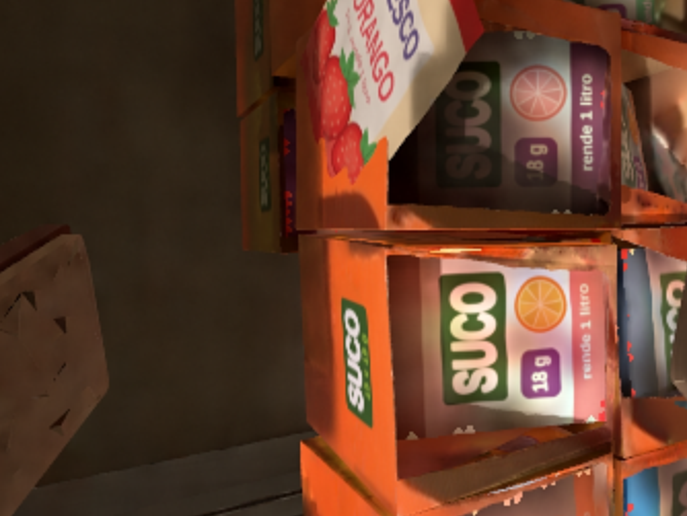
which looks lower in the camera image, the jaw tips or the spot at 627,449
The spot at 627,449.
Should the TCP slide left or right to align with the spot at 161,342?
Left.
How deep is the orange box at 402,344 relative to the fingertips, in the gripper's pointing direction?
About 12.4 cm.
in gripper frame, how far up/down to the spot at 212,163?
6.5 cm down.
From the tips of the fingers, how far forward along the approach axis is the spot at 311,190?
About 16.4 cm.
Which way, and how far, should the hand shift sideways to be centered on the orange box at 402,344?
0.6 cm to the right.
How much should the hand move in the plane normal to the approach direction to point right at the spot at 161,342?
17.1 cm to the left, then 19.1 cm down.
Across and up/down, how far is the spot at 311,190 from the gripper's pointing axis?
3.1 cm to the left, then 2.9 cm down.
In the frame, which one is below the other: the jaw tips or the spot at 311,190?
The jaw tips.
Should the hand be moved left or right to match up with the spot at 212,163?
Left.
